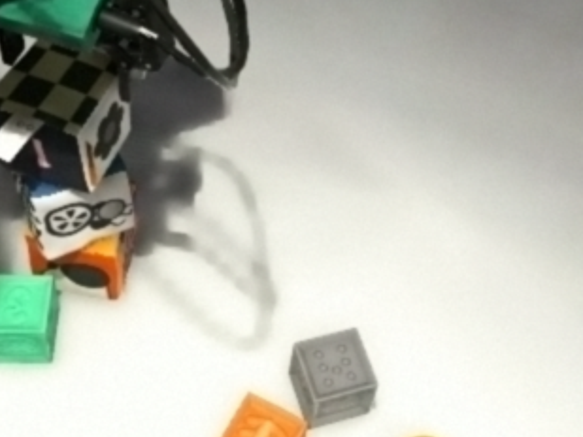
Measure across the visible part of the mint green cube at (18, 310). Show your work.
Actual size ≈ 7.5 cm
Edge pixels: (18, 275), (18, 363)
Size in pixels = 363 - 275 = 88 px
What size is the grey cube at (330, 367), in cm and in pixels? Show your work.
Actual size ≈ 7.6 cm
Edge pixels: (321, 335), (345, 419)
Size in pixels = sqrt((345 - 321)^2 + (419 - 335)^2) = 87 px
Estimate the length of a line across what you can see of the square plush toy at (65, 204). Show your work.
Actual size ≈ 8.4 cm
Edge pixels: (26, 217), (130, 184)
Size in pixels = sqrt((130 - 26)^2 + (217 - 184)^2) = 109 px
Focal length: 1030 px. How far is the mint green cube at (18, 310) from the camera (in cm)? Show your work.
Distance from the camera = focal length * actual size / size in pixels = 1030 * 7.5 / 88 = 87.8 cm
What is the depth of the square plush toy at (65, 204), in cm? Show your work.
Distance from the camera = focal length * actual size / size in pixels = 1030 * 8.4 / 109 = 79.4 cm
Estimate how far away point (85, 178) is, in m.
0.76
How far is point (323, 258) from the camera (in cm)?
95.3
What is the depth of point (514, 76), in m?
1.13
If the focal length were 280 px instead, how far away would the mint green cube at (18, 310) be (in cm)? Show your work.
Distance from the camera = focal length * actual size / size in pixels = 280 * 7.5 / 88 = 23.9 cm
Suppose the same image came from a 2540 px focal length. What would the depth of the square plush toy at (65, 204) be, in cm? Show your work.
Distance from the camera = focal length * actual size / size in pixels = 2540 * 8.4 / 109 = 195.7 cm
